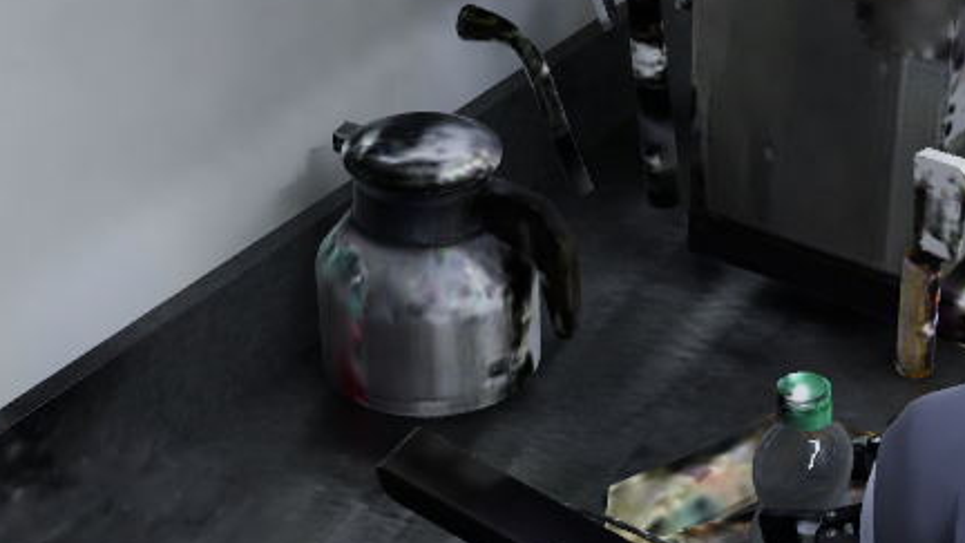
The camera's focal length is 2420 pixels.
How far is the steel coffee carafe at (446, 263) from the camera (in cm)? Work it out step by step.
True span ≈ 21.7 cm
Endpoints: (434, 112), (459, 413)
Span in the image = √((459 − 434)² + (413 − 112)²) = 302 px
Distance = focal length × true span ÷ span in the image = 2420 × 21.7 ÷ 302 = 173.9 cm
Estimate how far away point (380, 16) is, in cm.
180.9
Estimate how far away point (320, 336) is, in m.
1.834
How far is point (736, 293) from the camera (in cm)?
190.0
